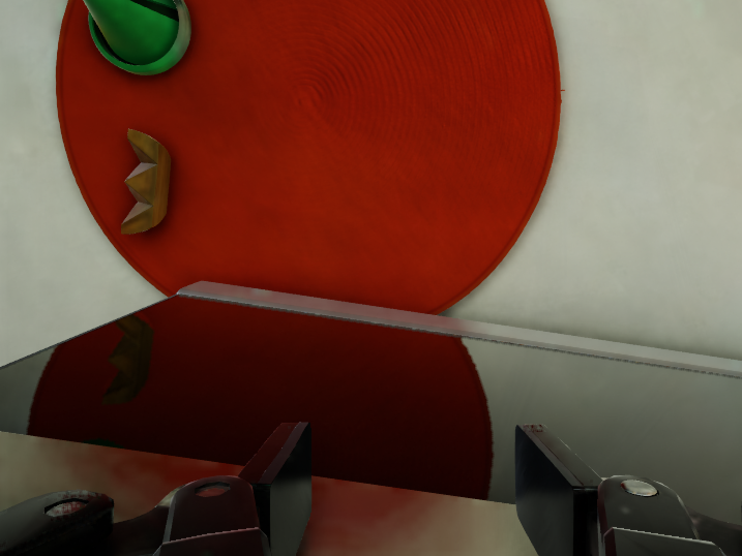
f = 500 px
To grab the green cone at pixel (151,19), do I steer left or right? Should be left.
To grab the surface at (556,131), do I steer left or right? Should be right.
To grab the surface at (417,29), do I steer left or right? Should be right.
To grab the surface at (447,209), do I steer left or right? Should be right.
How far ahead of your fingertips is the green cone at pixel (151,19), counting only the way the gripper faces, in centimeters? 21.0 centimeters ahead.
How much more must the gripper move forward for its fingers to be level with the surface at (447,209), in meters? 0.257 meters.
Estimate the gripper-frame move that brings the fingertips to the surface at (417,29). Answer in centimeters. Move the gripper 1.0 centimeters to the right, 22.7 centimeters up and 23.8 centimeters forward.
